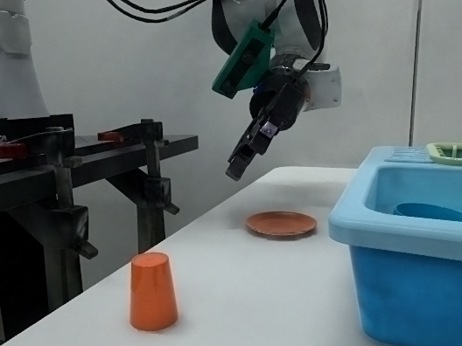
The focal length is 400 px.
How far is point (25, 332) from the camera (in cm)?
32.0
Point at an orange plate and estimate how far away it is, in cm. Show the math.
Position in the image: (272, 219)
Endpoints: (245, 223), (316, 223)
Span in the image = 316 − 245 = 71 px
Real span ≈ 9.7 cm
Distance from the camera = focal length × real span / span in the image = 400 × 9.7 / 71 = 54.6 cm
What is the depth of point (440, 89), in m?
0.88
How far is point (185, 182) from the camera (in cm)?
120.3
